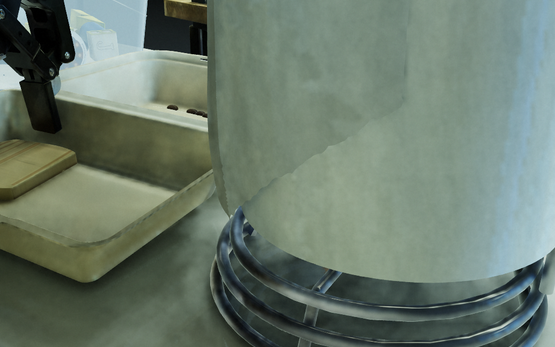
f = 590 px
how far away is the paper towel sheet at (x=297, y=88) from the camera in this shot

approximately 206 millimetres

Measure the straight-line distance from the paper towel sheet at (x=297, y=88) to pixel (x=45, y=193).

approximately 230 millimetres

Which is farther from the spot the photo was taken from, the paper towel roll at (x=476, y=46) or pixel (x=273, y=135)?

pixel (x=273, y=135)

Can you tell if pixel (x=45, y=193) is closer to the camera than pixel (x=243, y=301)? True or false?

false

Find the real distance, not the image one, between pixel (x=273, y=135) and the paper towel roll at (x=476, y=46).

approximately 78 millimetres

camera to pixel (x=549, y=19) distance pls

approximately 188 millimetres

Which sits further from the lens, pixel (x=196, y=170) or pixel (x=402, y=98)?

pixel (x=196, y=170)

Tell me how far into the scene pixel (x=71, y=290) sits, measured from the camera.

approximately 292 millimetres

